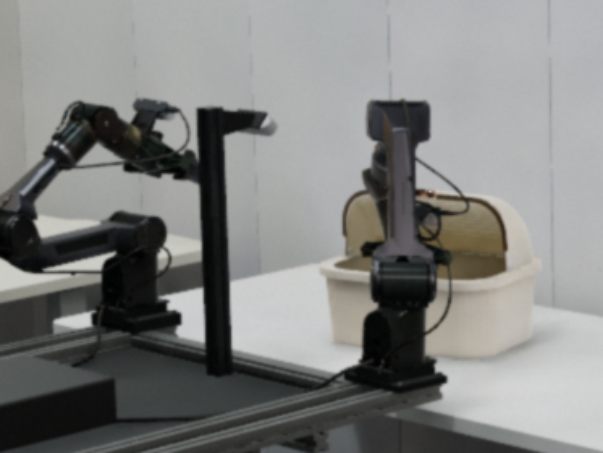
Input: Looking at this photo, what's the depth of the point at <134, 20>? A rough figure will do.
Output: 516cm
Input: Looking at this photo, what's the depth of the point at <455, 290>? A rough figure will do.
Output: 392cm
Input: Looking at this photo, what's the depth of the point at <0, 237>? A rough figure will do.
Output: 377cm
Input: Looking at this photo, what's the depth of the point at <254, 345>? A rough figure will do.
Output: 411cm
